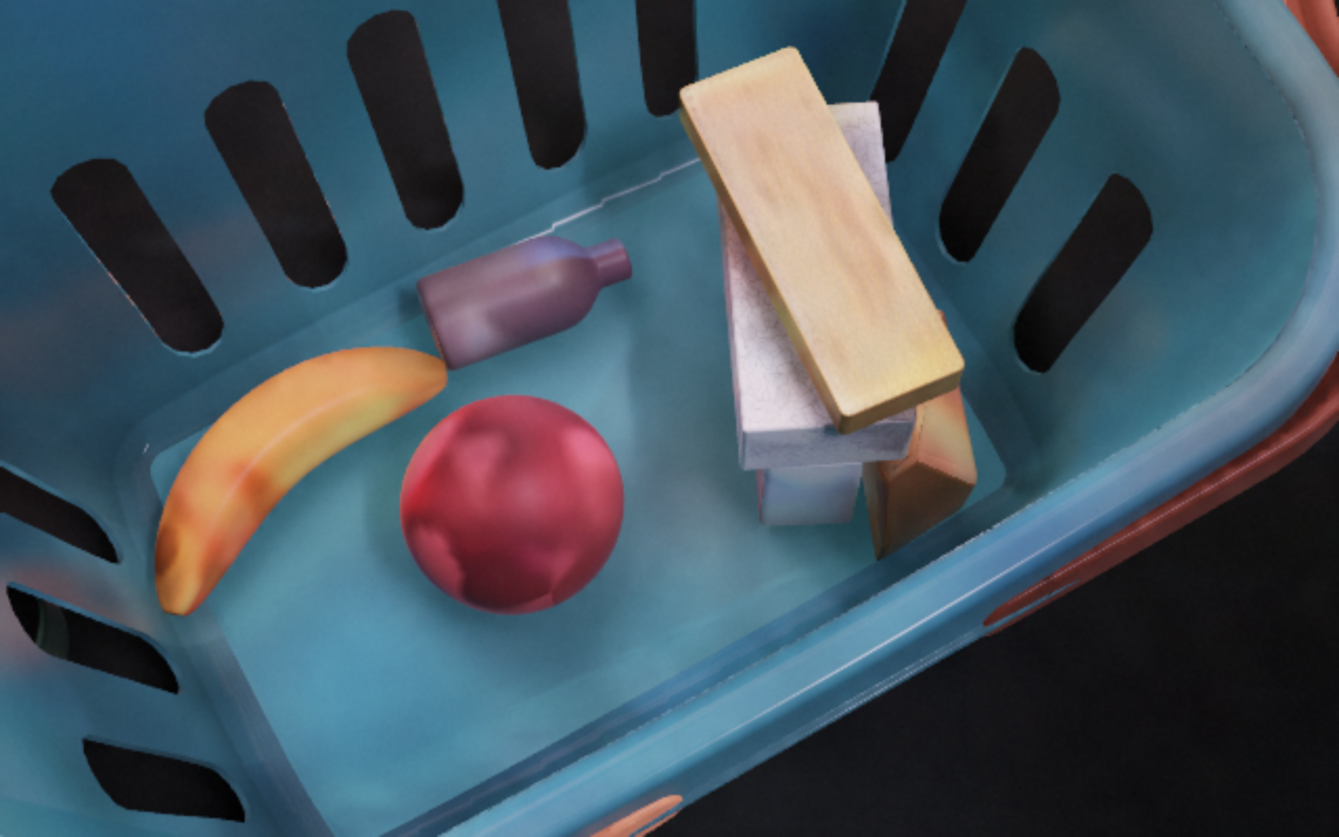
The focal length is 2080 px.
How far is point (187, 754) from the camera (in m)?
0.397
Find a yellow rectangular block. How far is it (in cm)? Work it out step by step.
Pixel: (850, 252)
Edges: (755, 271), (881, 207)
Size in pixels = sqrt((881 - 755)**2 + (271 - 207)**2) = 141 px
True size ~ 2.7 cm
Depth = focal length * true size / size in pixels = 2080 * 2.7 / 141 = 39.8 cm
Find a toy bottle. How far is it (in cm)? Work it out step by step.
Pixel: (513, 283)
Edges: (428, 327), (627, 255)
Size in pixels = sqrt((627 - 428)**2 + (327 - 255)**2) = 212 px
True size ~ 4.6 cm
Depth = focal length * true size / size in pixels = 2080 * 4.6 / 212 = 45.1 cm
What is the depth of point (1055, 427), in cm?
43.8
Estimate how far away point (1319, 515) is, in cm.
44.7
